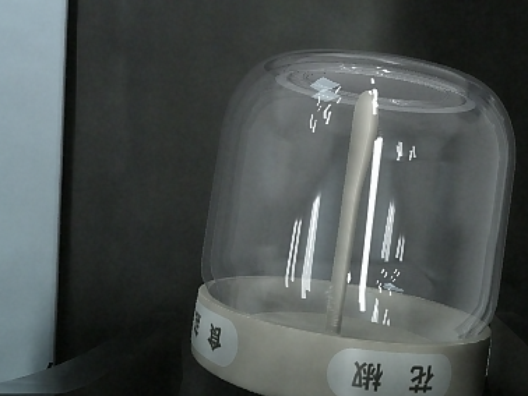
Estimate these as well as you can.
where's pixel [37, 73] from the tool tip, lateral vertical and depth
(Unit: cm) Roughly is fine. Answer in a sentence. Along the gripper's own axes, pixel [37, 73] is offset from the fingertips by 8 cm to the left, 7 cm up and 1 cm forward.
Approach-axis distance from fingertips to pixel [192, 158], please. (Unit: cm) Roughly is fine. Answer in a sentence. The forward distance from the fingertips along the approach axis to pixel [192, 158] is 3 cm.
How far is the fingertip position from pixel [222, 35]? (Unit: cm) Roughly is fine. Answer in a sentence. From the end effector fingertips to pixel [222, 35] it is 10 cm.
How far sideways must you move the gripper to be aligned with pixel [192, 158]? (Unit: cm) Roughly is fine. Answer in a sentence. With respect to the gripper tips, the lateral displacement of pixel [192, 158] is 4 cm to the left.
